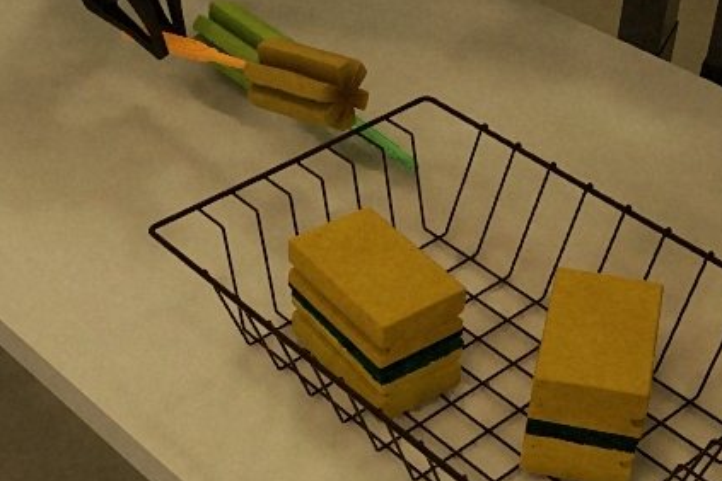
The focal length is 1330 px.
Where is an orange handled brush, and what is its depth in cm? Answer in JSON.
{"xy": [302, 98], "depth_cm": 97.0}
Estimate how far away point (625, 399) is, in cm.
73.5
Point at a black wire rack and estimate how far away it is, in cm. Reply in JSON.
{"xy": [412, 442], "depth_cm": 70.5}
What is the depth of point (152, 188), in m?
1.033
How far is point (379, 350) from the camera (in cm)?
80.2
